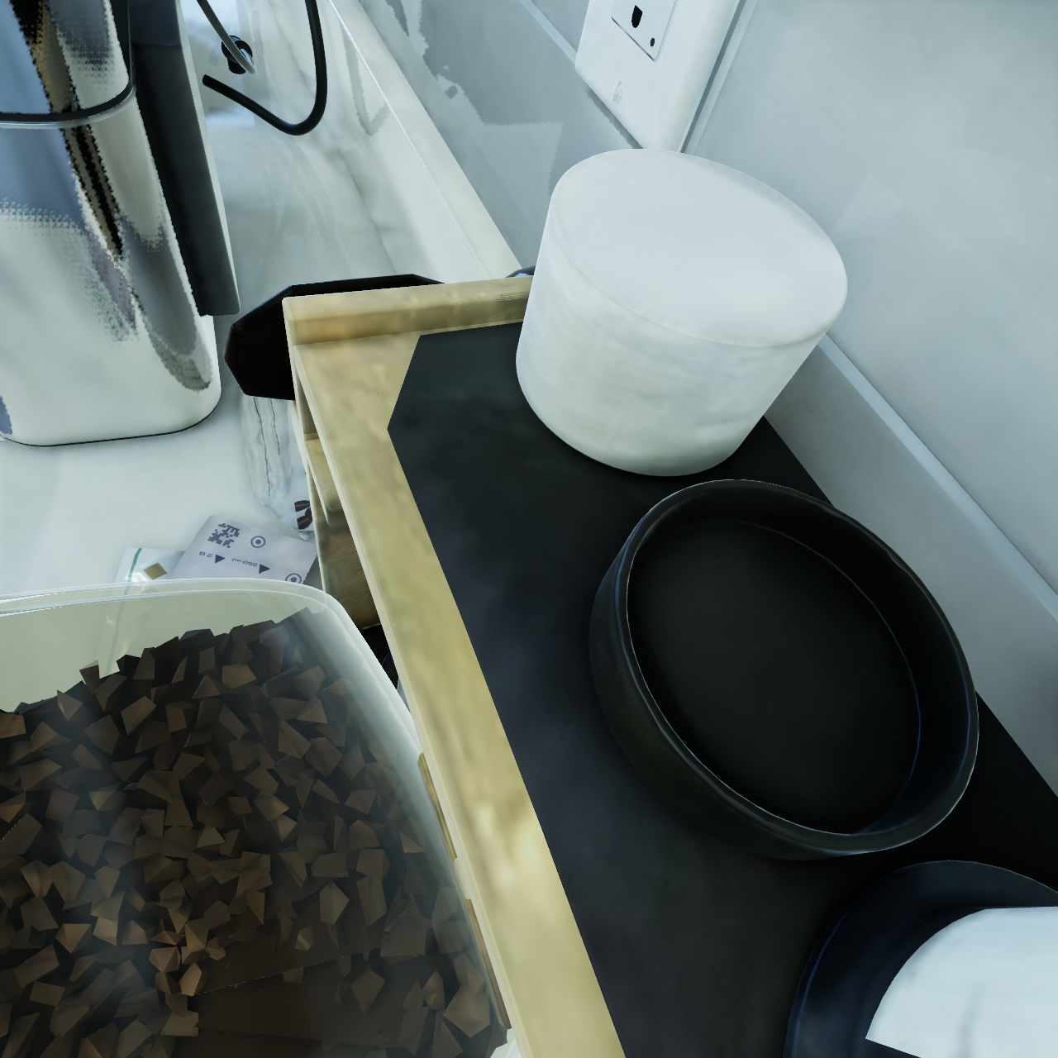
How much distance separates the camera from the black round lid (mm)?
123
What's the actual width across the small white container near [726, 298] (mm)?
58
